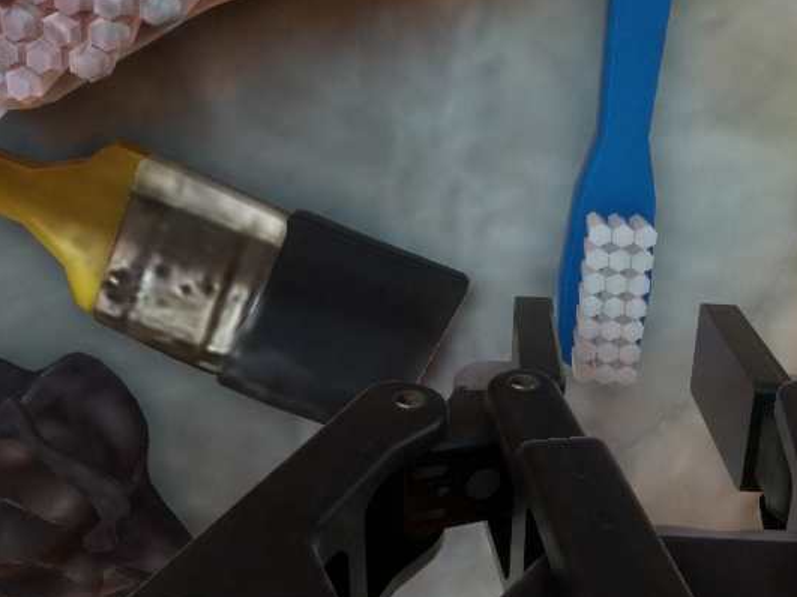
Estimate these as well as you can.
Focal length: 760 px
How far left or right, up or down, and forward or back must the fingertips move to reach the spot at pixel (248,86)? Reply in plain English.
Move 0.091 meters left, 0.052 meters up and 0.036 meters forward.
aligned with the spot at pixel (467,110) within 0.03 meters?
no
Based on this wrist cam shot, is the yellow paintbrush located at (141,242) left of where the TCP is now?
yes
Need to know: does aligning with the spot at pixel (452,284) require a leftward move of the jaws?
yes
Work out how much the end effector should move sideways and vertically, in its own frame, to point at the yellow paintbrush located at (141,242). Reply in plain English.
Aligning the claw with the yellow paintbrush located at (141,242) in the gripper frame takes 0.119 meters left and 0.013 meters up.
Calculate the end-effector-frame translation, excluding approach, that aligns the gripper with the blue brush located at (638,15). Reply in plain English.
Just 0.005 meters right and 0.069 meters up.
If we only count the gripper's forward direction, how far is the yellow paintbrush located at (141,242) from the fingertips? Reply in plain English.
0.027 meters forward.
